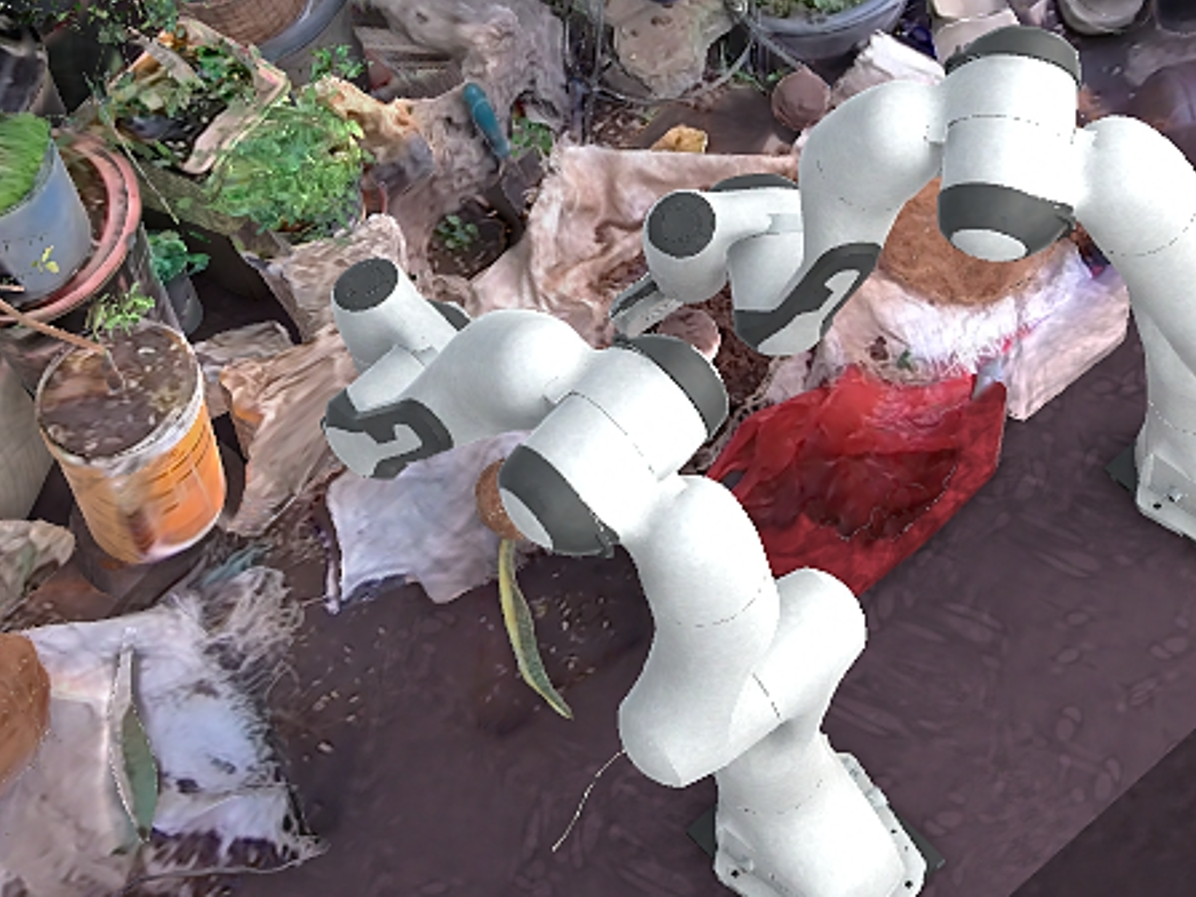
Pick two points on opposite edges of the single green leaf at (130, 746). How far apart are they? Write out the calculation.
Actual size ≈ 19.9 cm
Edge pixels: (118, 664), (144, 840)
Size in the image = √((144 - 118)² + (840 - 664)²) = 178 px
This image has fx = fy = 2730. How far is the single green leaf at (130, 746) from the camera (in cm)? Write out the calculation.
Depth = focal length × actual size / size in the image = 2730 × 19.9 / 178 = 305.2 cm
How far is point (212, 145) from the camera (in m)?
3.11
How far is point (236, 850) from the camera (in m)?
2.91
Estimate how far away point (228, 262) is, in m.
3.29
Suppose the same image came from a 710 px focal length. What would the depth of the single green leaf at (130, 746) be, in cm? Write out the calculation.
Depth = focal length × actual size / size in the image = 710 × 19.9 / 178 = 79.4 cm
